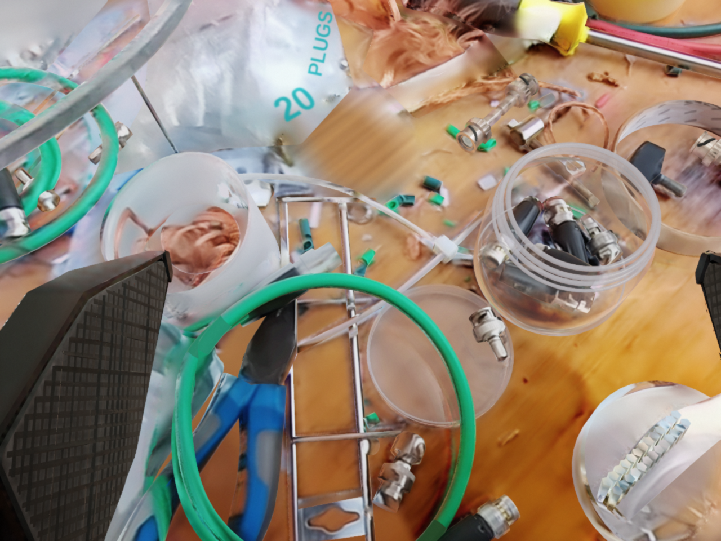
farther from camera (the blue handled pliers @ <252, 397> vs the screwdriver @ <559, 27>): screwdriver
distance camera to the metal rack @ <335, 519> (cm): 28.1
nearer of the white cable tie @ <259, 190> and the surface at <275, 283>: surface at <275, 283>
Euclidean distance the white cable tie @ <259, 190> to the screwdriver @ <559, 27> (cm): 18.7
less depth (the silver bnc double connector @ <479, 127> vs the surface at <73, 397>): surface at <73, 397>
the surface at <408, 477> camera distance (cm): 27.9
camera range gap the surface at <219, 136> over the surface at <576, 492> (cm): 7.7
